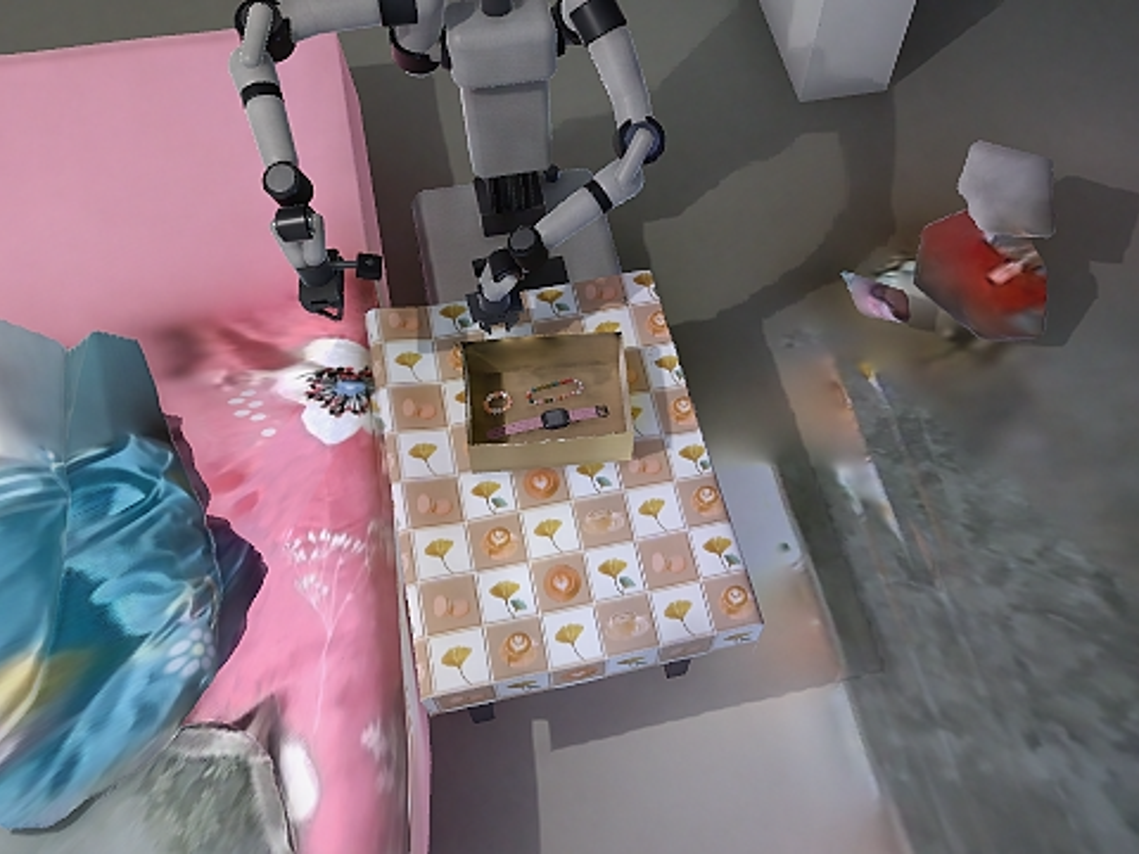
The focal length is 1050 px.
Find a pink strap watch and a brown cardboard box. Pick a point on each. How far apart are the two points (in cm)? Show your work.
Pink strap watch: pixel (554, 416), depth: about 205.1 cm
Brown cardboard box: pixel (584, 354), depth: about 209.0 cm
Difference across the image: about 13.6 cm
Depth difference = 209.0 - 205.1 = 3.9 cm
Total distance = sqrt(difference across the image^2 + depth difference^2) = sqrt(13.6^2 + 3.9^2) = 14.1 cm
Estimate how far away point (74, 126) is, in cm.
227.7
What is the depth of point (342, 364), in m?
2.051
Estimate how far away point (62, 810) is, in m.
1.557
